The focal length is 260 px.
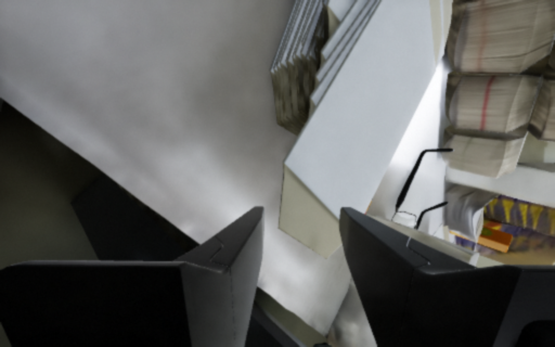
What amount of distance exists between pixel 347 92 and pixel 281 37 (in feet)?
0.18

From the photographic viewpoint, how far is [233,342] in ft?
0.21

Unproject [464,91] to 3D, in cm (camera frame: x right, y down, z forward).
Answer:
(26.6, -11.6, 36.7)

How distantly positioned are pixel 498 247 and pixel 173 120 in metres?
0.90

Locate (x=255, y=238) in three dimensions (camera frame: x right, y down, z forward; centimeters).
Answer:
(-0.7, 2.1, 8.5)

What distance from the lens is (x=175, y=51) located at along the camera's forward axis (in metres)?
0.11

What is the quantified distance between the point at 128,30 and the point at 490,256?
1261mm

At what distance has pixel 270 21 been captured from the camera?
14.4cm

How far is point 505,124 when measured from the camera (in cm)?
36.6

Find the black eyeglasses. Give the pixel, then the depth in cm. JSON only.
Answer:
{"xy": [403, 216], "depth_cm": 35.8}

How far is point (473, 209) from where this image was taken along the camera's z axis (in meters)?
0.57

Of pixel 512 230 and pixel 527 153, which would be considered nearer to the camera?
pixel 527 153

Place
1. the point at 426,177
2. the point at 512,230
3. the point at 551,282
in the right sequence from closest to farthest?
1. the point at 551,282
2. the point at 426,177
3. the point at 512,230

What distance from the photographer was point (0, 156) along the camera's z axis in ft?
2.40

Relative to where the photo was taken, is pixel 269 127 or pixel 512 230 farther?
pixel 512 230

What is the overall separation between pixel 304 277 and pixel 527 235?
861mm

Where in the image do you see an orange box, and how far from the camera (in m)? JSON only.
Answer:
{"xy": [497, 235], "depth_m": 0.688}

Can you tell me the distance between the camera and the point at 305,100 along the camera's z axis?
6.14 inches

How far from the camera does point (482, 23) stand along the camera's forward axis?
11.92 inches
